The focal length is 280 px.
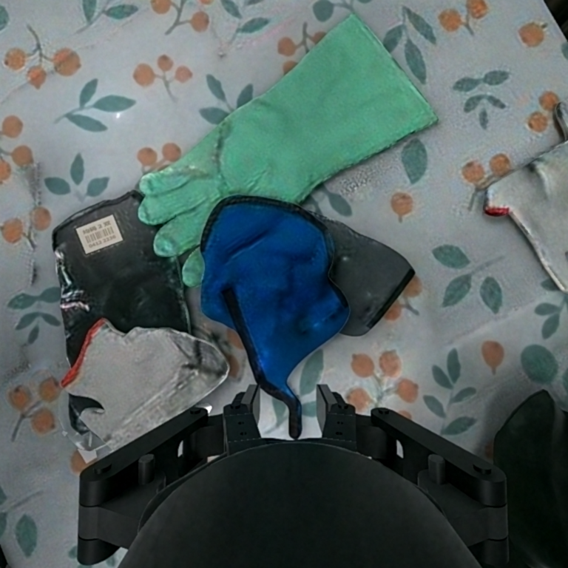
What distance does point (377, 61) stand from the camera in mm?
271

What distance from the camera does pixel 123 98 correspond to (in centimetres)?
27.6

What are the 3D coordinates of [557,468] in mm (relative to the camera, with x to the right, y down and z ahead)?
(201, 136, 209)

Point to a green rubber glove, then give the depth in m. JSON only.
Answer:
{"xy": [367, 87], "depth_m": 0.269}

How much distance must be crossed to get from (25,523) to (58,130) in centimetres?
36.3

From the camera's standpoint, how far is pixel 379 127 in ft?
0.876

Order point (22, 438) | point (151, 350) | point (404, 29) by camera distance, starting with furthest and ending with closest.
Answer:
point (404, 29) > point (22, 438) > point (151, 350)

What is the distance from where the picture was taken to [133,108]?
10.85 inches

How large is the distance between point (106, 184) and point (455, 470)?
32.8 cm

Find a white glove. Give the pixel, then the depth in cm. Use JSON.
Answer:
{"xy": [136, 402], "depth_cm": 23.6}

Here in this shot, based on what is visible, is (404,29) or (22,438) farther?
(404,29)

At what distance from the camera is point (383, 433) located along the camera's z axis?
130 millimetres

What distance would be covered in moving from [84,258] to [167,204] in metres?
0.089

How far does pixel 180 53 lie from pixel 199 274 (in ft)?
0.724

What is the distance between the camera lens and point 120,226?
10.09 inches

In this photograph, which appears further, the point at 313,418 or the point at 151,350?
the point at 313,418

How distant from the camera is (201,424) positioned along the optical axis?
13.0 cm

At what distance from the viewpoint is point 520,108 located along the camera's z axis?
275 mm

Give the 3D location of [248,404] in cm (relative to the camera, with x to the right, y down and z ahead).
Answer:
(-1.9, 6.3, 14.9)
